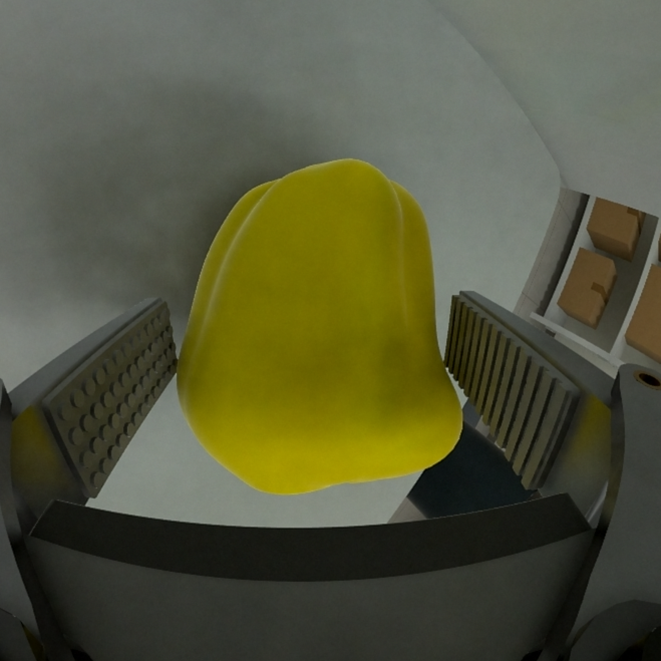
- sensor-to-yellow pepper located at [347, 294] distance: 60 millimeters
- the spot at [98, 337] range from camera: 62 millimeters
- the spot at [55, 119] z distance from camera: 73 millimeters
